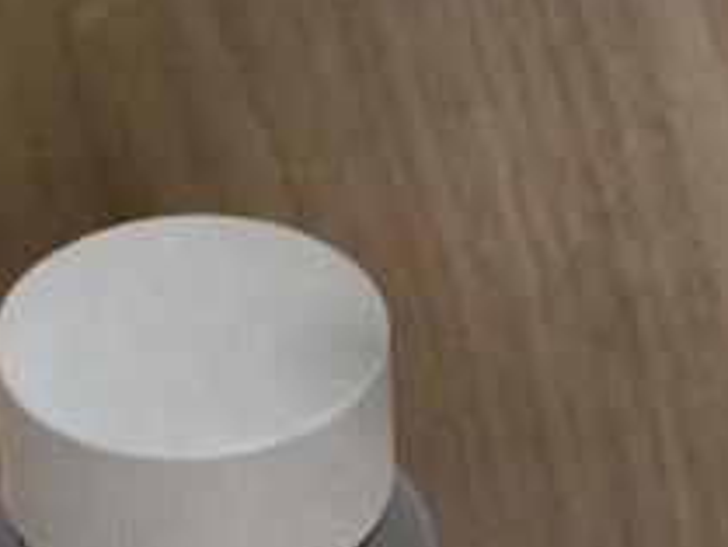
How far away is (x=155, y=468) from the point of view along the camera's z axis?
472 millimetres

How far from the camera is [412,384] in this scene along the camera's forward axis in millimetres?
609

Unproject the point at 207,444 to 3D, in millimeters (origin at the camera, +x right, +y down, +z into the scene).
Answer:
(-14, 15, 472)

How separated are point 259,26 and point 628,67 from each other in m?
0.048

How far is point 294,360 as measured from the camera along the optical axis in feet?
1.580

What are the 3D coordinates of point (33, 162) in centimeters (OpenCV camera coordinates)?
(-4.1, -1.4, 64.6)

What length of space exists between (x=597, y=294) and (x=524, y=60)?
5.0cm

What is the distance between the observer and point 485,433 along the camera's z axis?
0.601 metres

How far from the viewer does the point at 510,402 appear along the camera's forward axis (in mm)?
606

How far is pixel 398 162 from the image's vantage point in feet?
2.115

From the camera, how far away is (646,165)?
2.110 ft

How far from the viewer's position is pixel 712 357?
2.007ft

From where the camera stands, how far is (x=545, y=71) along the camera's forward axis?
0.660 metres

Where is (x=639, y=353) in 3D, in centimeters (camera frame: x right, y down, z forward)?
(3.2, 0.9, 61.3)
